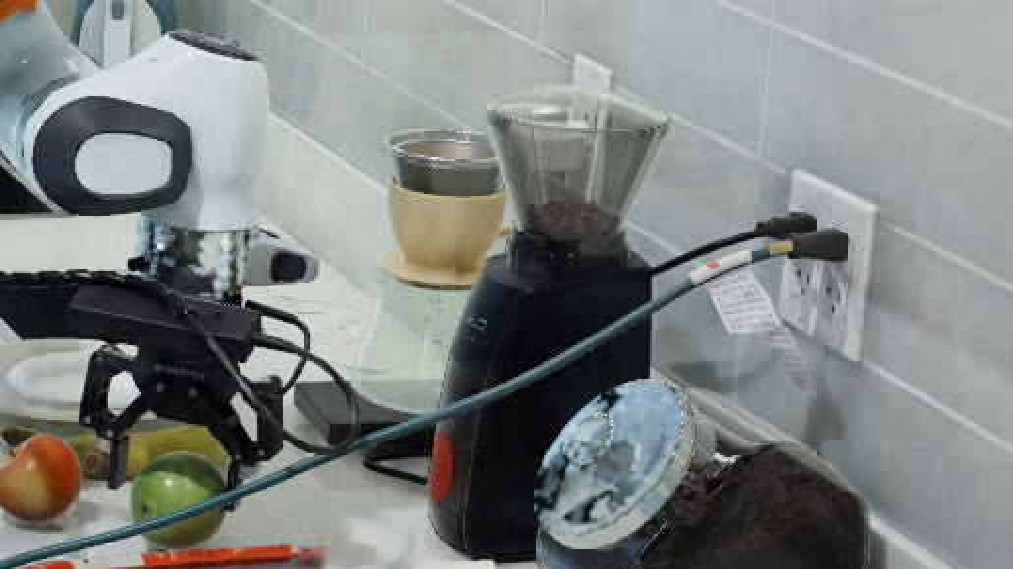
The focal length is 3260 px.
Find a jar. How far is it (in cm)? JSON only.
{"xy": [578, 475], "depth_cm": 221.2}
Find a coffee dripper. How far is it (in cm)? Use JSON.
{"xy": [458, 244], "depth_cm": 266.8}
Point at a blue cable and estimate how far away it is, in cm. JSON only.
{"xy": [468, 405], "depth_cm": 226.8}
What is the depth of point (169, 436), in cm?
257.0
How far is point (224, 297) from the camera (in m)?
2.356
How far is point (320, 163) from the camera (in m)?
3.242
